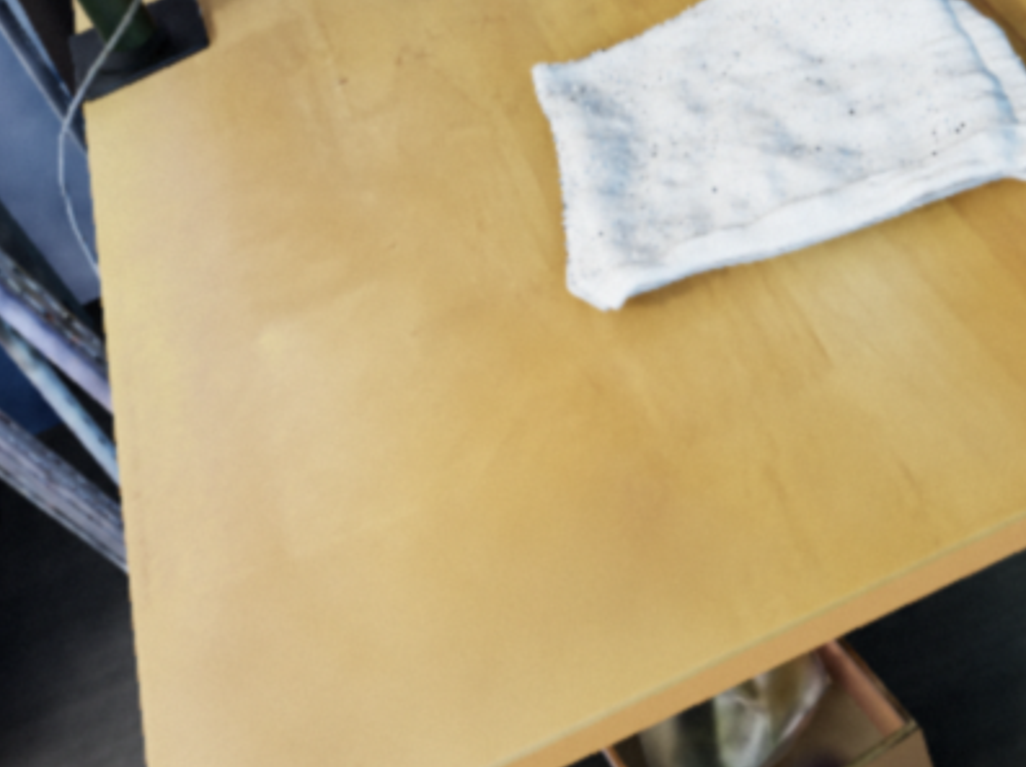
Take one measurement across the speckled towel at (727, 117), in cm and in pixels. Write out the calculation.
Real span ≈ 20.8 cm
Edge pixels: (558, 169), (1005, 34)
Span in the image = sqrt((1005 - 558)^2 + (169 - 34)^2) = 467 px
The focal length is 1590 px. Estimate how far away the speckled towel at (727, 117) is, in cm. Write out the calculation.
Depth = focal length * real span / span in the image = 1590 * 20.8 / 467 = 70.8 cm
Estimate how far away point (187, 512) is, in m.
0.685
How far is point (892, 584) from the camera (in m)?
0.557
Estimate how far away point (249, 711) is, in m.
0.601
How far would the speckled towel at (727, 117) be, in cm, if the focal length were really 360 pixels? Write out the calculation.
Depth = focal length * real span / span in the image = 360 * 20.8 / 467 = 16.0 cm
